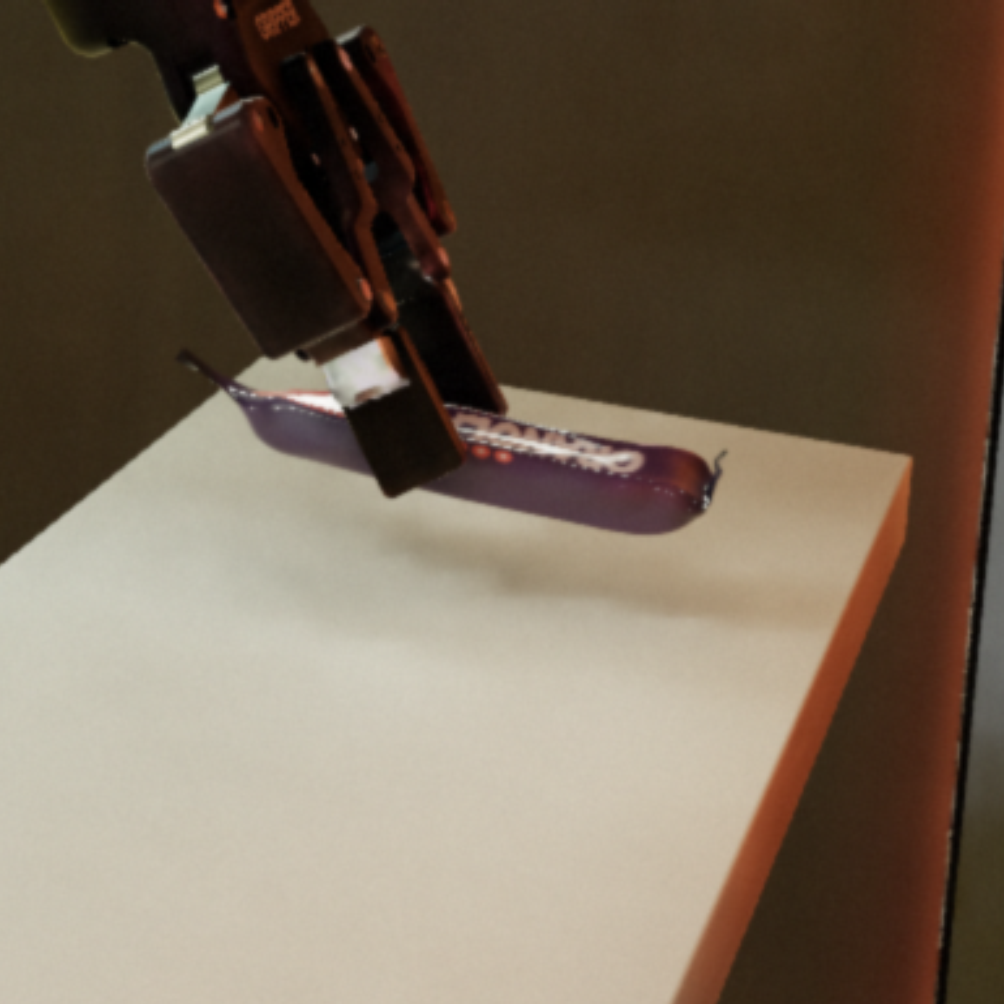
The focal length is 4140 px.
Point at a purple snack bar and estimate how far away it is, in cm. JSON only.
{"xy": [528, 483], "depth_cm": 98.2}
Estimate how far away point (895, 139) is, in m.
1.393
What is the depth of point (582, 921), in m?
0.796
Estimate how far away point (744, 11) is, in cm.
139.2
